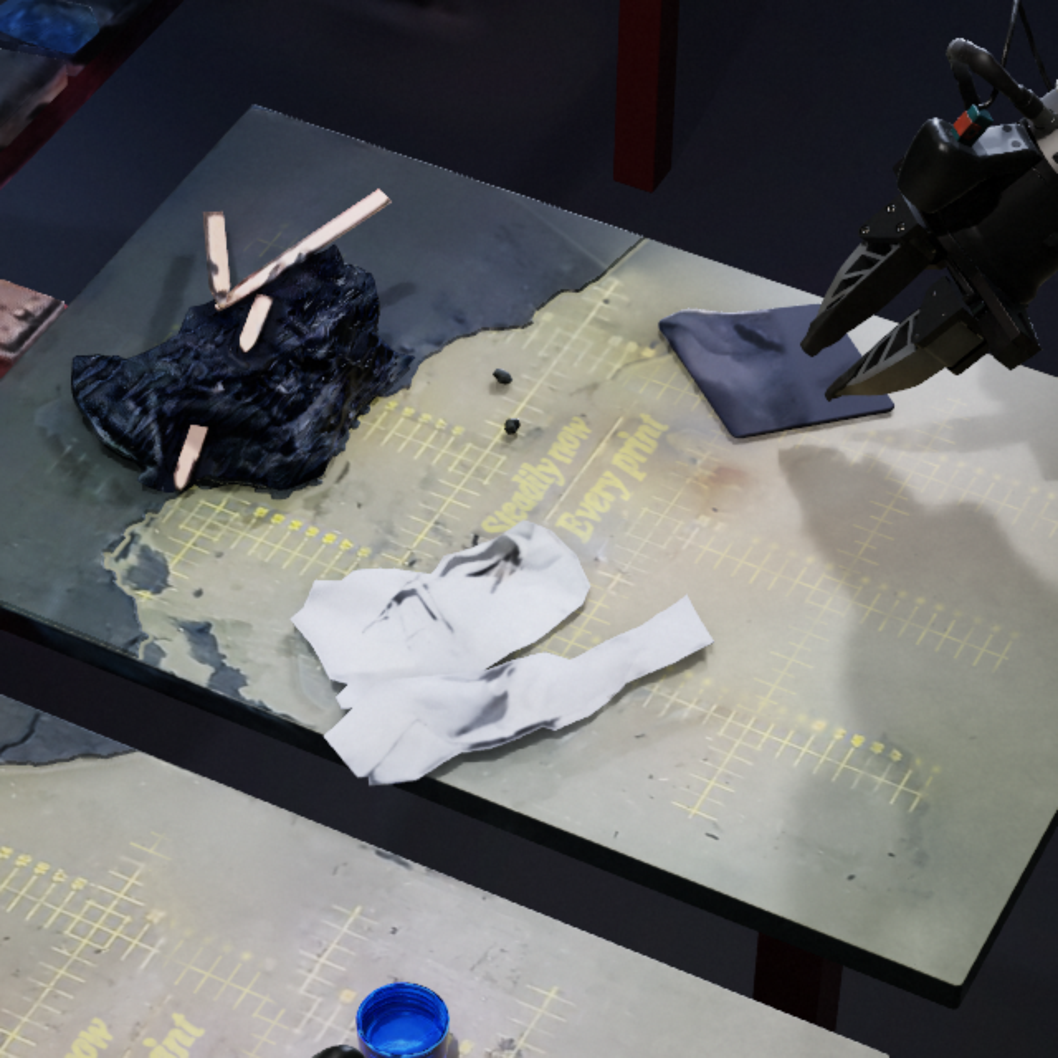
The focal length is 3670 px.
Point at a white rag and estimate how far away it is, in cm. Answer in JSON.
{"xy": [381, 629], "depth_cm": 177.4}
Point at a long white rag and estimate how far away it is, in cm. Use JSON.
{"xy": [450, 706], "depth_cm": 174.6}
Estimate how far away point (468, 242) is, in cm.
200.8
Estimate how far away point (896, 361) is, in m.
1.843
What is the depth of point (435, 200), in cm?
203.2
